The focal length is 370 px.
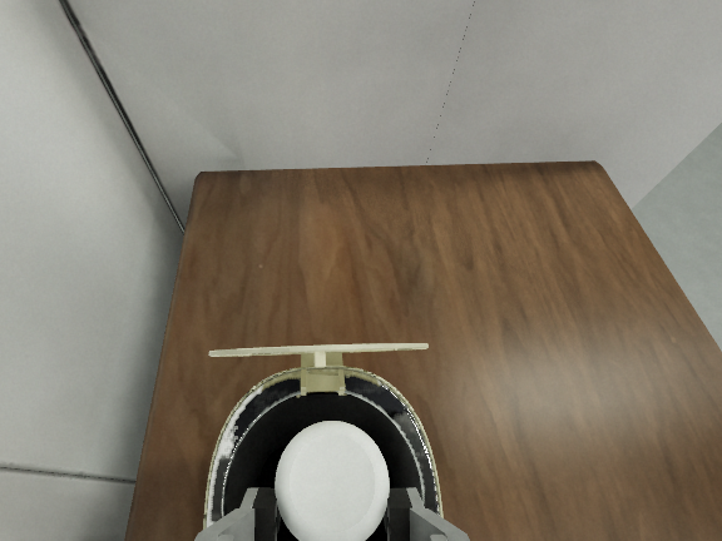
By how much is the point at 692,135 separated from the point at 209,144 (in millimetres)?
671

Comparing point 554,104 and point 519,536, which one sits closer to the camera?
point 519,536

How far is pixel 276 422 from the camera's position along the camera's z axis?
0.268 m

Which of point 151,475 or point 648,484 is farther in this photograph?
point 648,484

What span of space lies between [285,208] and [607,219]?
0.427 m

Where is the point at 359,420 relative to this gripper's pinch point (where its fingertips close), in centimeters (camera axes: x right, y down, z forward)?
(1.1, 0.9, 11.7)

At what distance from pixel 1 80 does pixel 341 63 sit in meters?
0.301

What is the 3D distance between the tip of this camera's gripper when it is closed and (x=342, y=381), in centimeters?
5.6

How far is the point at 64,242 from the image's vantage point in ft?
1.039

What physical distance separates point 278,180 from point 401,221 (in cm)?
18.0

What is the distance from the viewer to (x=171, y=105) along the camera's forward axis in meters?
0.420

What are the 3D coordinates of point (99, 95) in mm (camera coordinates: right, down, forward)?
(-289, -192, 384)

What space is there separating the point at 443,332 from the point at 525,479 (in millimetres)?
148

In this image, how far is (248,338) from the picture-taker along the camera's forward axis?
384mm

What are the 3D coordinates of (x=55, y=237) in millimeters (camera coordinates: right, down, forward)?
(-271, -29, 305)

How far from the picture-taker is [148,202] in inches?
19.34

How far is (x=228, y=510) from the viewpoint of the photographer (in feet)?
0.727

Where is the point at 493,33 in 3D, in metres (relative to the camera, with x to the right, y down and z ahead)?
(0.136, -0.250, 0.402)

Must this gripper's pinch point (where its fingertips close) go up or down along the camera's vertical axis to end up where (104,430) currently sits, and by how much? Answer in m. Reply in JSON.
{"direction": "down", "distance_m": 0.060}

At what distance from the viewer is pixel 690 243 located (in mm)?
1530

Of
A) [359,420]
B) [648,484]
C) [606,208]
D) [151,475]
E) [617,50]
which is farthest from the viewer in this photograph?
[606,208]

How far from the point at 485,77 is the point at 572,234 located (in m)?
0.226

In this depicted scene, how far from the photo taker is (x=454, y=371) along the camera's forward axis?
38.7cm

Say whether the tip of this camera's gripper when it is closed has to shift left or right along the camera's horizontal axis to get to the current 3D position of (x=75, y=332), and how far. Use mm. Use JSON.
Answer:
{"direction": "left", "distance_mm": 254}

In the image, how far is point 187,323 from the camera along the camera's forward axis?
1.267ft

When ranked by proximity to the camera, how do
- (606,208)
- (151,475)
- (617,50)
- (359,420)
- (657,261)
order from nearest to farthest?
1. (359,420)
2. (151,475)
3. (617,50)
4. (657,261)
5. (606,208)

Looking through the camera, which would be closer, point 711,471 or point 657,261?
point 711,471
